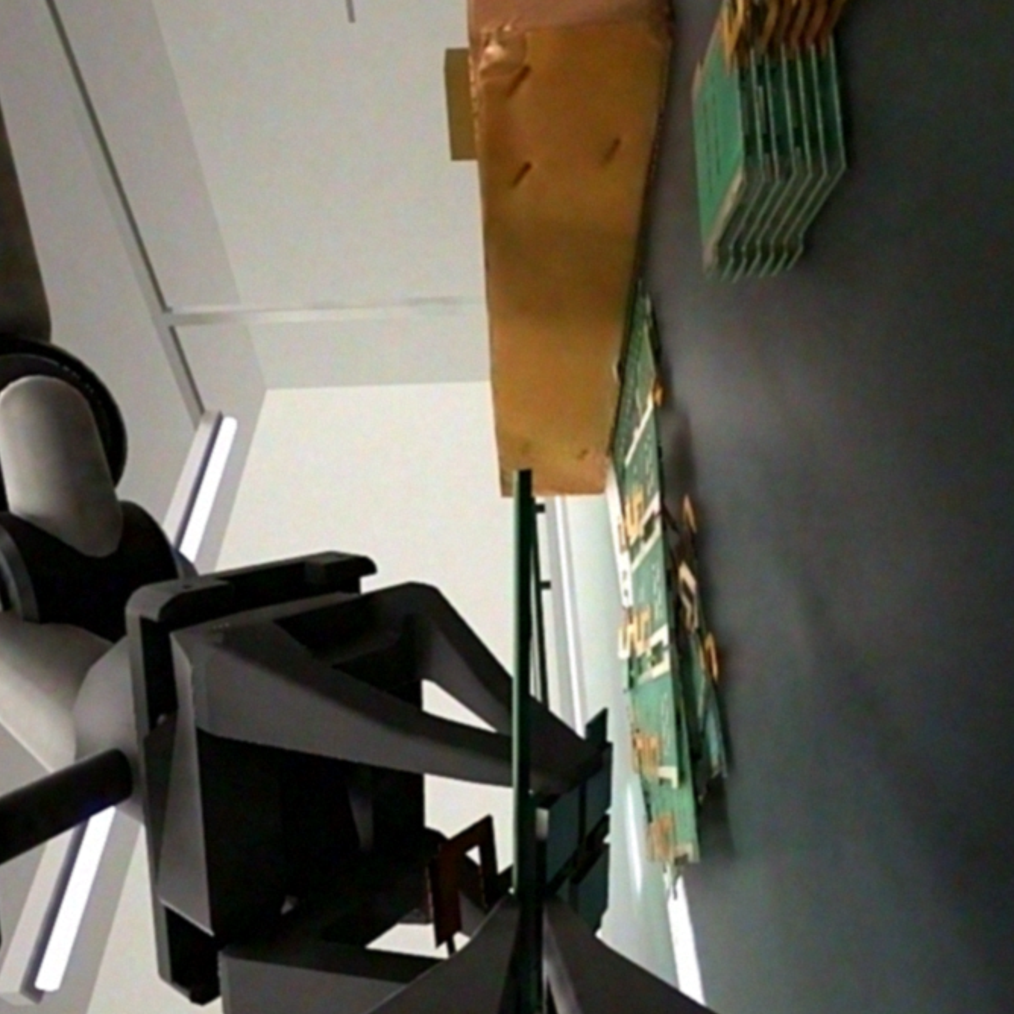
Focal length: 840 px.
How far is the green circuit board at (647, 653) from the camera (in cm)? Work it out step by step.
Real size ≈ 16.3 cm
Edges: (633, 432), (656, 784)
Size in the image = √((656 - 633)² + (784 - 432)²) = 353 px
Depth = focal length · real size / size in the image = 840 · 16.3 / 353 = 38.8 cm
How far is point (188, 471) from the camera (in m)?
1.77
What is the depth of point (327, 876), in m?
0.21
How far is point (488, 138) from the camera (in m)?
0.38
